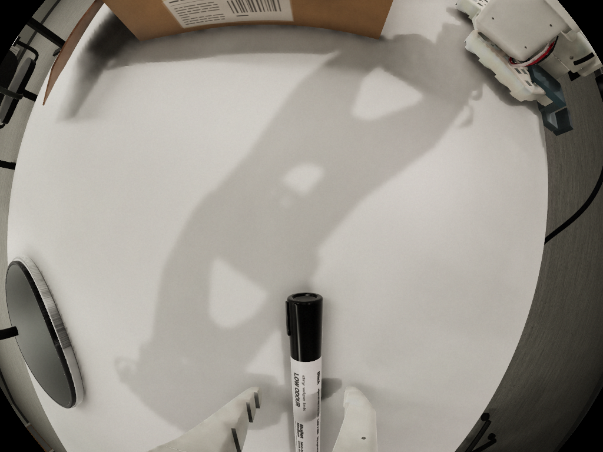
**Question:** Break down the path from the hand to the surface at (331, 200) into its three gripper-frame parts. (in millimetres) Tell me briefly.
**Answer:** Roughly 21 mm to the right, 97 mm up and 5 mm forward.

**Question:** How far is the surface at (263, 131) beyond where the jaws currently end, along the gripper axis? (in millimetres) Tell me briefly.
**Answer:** Roughly 6 mm ahead of the tips.

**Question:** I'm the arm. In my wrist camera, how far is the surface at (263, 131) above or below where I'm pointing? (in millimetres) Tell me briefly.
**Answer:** 133 mm up.

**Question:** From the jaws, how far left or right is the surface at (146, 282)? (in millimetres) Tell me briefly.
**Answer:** Something like 85 mm to the left.

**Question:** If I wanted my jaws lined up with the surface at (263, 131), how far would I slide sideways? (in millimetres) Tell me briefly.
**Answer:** It comes to 13 mm to the left.

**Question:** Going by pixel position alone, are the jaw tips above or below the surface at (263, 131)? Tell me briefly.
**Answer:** In the shot, the jaw tips are below the surface at (263, 131).

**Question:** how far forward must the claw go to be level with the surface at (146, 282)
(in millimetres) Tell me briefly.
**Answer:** Around 13 mm to go.

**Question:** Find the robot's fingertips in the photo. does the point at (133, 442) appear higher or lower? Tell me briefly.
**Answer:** The point at (133, 442) is lower in the photo.

